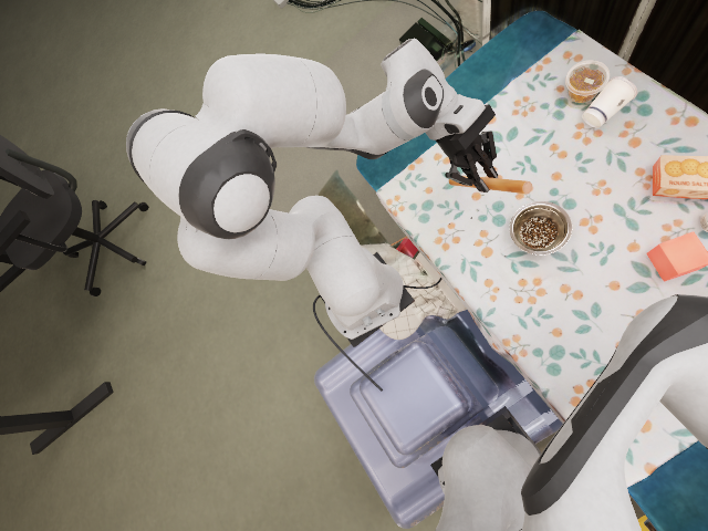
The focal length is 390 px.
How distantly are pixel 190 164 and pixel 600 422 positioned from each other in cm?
42.5

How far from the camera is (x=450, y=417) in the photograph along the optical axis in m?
0.90

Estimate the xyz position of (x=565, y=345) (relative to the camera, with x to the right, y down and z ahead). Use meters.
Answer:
(0.480, 0.182, 0.882)

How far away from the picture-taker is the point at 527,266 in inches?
37.47

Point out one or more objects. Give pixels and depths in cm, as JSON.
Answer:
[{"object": "orange block", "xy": [678, 257], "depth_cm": 79.6}, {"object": "steel bowl", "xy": [560, 219], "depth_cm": 92.5}, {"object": "cracker box", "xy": [687, 168], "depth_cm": 84.8}, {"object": "rolling pin", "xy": [511, 185], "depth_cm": 78.2}, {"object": "white paper cup", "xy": [594, 115], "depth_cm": 94.1}]

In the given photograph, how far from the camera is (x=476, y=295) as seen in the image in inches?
38.25

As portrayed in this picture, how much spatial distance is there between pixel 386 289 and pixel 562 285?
41.2 cm

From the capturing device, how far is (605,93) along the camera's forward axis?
93.9 centimetres

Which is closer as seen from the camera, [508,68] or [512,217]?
[512,217]

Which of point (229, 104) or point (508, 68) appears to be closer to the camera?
point (229, 104)

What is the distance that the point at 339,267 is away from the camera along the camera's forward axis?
2.211 ft

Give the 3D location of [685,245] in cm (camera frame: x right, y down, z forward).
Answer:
(67.8, -4.2, 79.8)

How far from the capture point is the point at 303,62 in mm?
479

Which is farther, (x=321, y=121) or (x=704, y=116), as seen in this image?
(x=704, y=116)

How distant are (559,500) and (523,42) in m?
1.21

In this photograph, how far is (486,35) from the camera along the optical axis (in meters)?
1.61

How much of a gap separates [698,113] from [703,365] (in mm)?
916

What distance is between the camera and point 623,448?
0.946 feet
